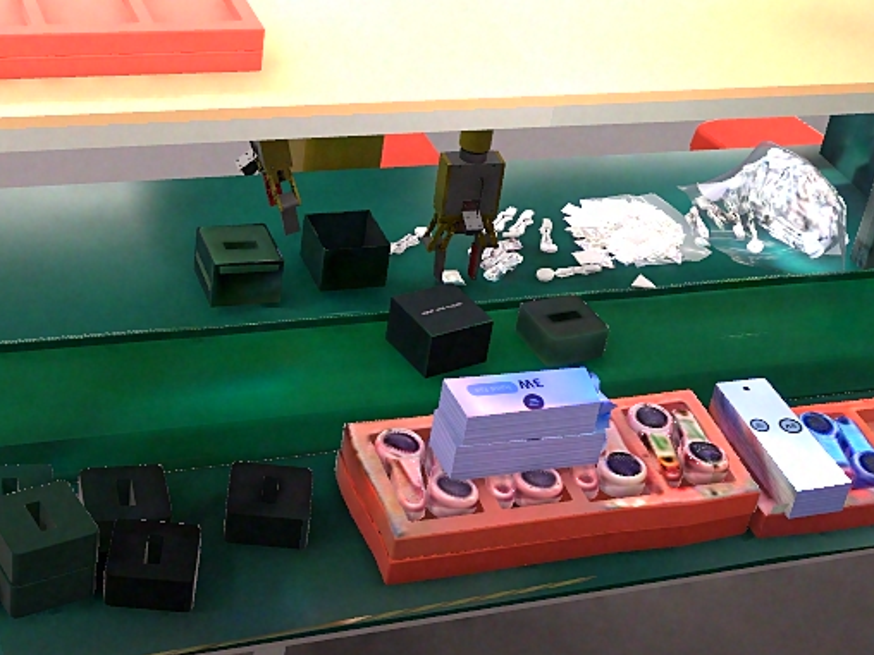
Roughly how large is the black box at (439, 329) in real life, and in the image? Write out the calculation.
Actual span ≈ 15.7 cm
Edges: (389, 342), (490, 317)
Apparent span = √((490 − 389)² + (342 − 317)²) = 104 px
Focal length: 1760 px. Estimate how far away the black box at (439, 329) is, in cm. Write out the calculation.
Distance from the camera = focal length × actual span ÷ apparent span = 1760 × 15.7 ÷ 104 = 265.7 cm
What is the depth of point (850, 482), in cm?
235.1
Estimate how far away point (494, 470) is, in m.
2.25
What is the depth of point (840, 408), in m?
2.58
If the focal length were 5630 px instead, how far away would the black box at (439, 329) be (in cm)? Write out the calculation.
Distance from the camera = focal length × actual span ÷ apparent span = 5630 × 15.7 ÷ 104 = 849.9 cm
